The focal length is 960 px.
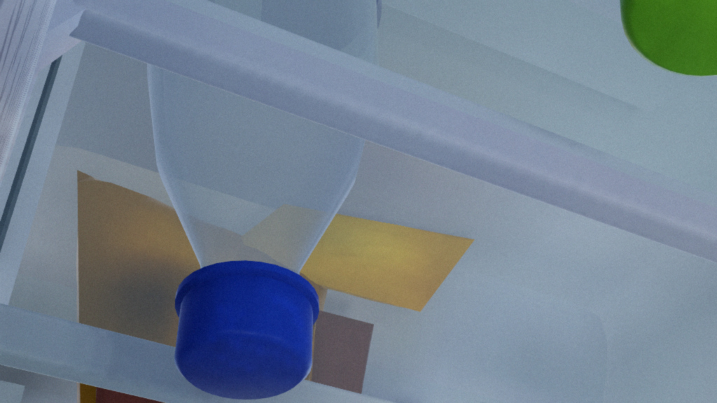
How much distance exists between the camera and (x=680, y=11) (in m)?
0.160

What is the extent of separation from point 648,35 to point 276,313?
0.332 feet

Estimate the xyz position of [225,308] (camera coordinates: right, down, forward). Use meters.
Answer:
(-0.030, 0.024, 0.214)

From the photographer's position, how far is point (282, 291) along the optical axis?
221mm

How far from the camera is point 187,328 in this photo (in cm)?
21.7

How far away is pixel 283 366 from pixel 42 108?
0.391ft

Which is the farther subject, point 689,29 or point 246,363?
point 246,363

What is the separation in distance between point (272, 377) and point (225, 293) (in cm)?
2.4

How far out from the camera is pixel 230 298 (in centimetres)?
21.6

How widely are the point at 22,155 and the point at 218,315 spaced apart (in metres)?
0.095

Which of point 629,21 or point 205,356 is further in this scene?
point 205,356

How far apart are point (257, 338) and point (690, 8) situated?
11.3 centimetres

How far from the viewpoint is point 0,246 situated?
251mm

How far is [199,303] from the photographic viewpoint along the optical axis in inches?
8.60

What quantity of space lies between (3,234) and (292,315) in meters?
0.088

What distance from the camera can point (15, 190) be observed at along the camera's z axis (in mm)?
263

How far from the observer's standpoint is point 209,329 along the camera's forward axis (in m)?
0.212

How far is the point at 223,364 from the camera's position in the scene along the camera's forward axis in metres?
0.219

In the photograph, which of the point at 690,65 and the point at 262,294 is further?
the point at 262,294

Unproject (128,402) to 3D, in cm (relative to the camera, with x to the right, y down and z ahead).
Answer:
(-11.4, 9.9, 47.2)

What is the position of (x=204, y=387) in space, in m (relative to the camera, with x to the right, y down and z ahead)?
(-0.037, 0.044, 0.228)
